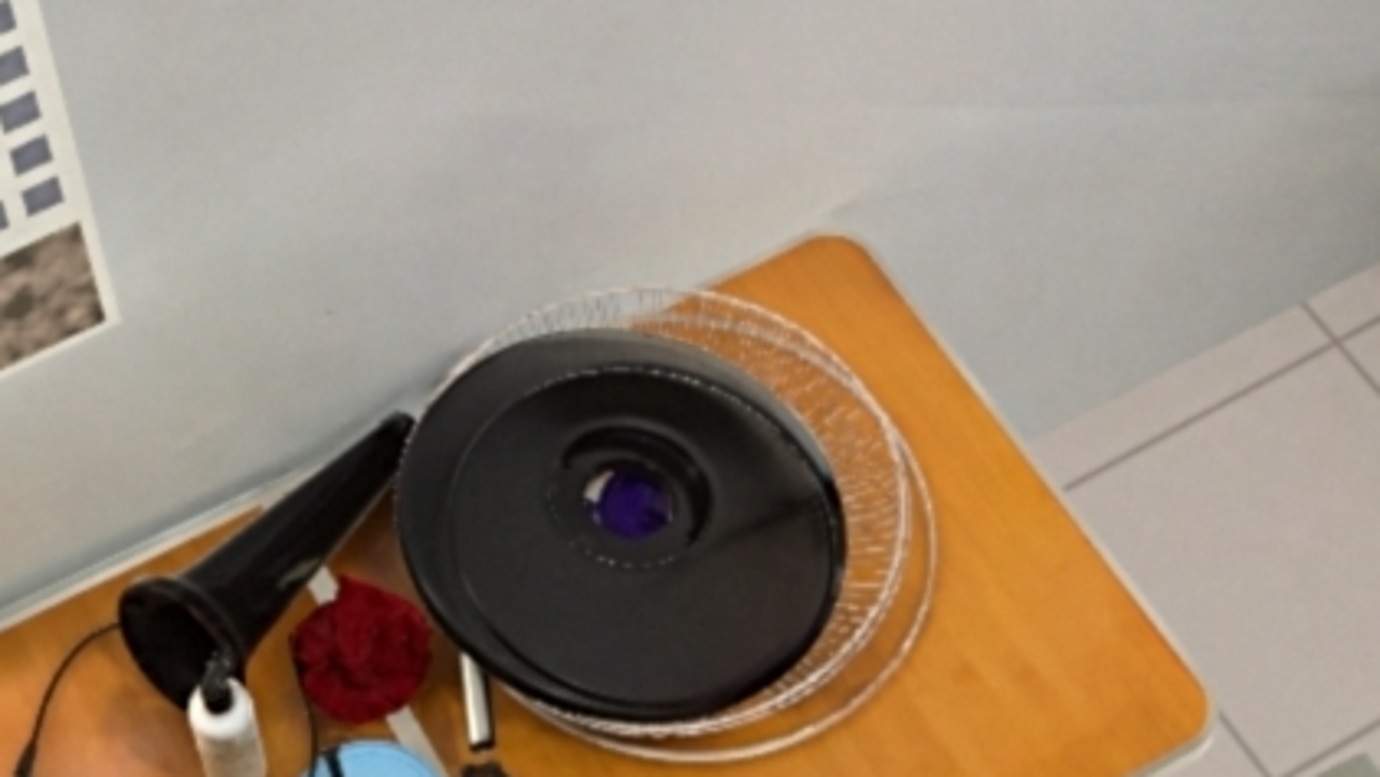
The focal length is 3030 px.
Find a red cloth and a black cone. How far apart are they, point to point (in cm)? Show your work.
Red cloth: at (385, 631), depth ≈ 249.8 cm
Black cone: at (175, 611), depth ≈ 254.5 cm
Difference in the image plane ≈ 17.8 cm
Depth difference = 254.5 − 249.8 = 4.7 cm
Straight-line distance = √(difference in the image plane² + depth difference²) = √(17.8² + 4.7²) = 18.4 cm
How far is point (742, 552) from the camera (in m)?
2.511
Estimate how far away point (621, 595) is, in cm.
247.7
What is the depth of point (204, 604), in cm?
245.2
